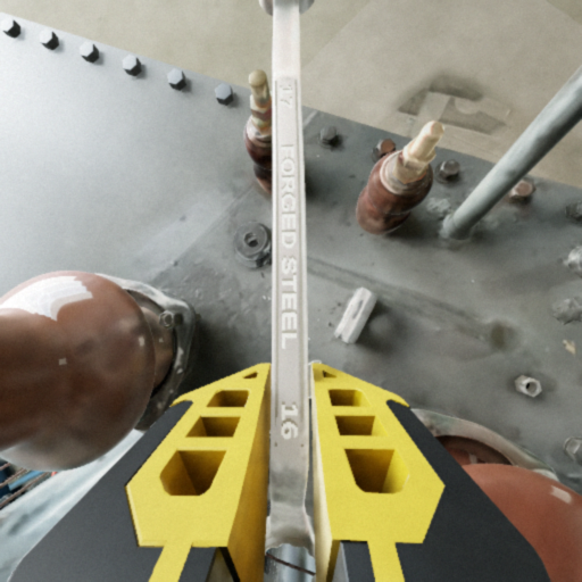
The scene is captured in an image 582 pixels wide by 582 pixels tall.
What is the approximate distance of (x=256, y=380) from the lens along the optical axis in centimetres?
7.5

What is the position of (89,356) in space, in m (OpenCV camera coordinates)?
(-0.118, 0.038, 0.128)

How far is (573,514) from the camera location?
0.106m

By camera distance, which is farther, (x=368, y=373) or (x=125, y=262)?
(x=125, y=262)

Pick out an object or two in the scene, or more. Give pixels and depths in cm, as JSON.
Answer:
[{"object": "small brown bushing", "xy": [413, 173], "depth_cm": 15.0}, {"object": "long grey pipe", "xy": [512, 168], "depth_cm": 16.8}, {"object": "grey metal lug", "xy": [348, 332], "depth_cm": 19.0}, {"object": "dark washer", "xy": [262, 237], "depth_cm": 23.4}, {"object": "silver ring spanner", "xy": [296, 429], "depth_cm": 6.9}, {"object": "steel nut", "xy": [521, 382], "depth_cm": 19.9}]

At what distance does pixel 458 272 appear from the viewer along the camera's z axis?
21.6cm

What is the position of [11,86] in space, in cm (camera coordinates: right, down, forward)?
(-36.3, -26.5, 28.4)

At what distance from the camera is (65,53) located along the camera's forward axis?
278 mm

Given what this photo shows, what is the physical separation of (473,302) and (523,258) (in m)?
0.063

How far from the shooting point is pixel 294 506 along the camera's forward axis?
72 mm

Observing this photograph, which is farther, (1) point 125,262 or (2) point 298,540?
(1) point 125,262

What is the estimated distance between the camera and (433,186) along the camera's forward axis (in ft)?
0.733

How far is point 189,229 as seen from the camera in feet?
0.813

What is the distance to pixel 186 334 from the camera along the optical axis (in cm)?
19.6

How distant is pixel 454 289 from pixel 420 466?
8.86 inches

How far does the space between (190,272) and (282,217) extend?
0.198m

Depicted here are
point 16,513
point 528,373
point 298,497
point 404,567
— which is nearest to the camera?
point 404,567

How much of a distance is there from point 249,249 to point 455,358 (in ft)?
0.765
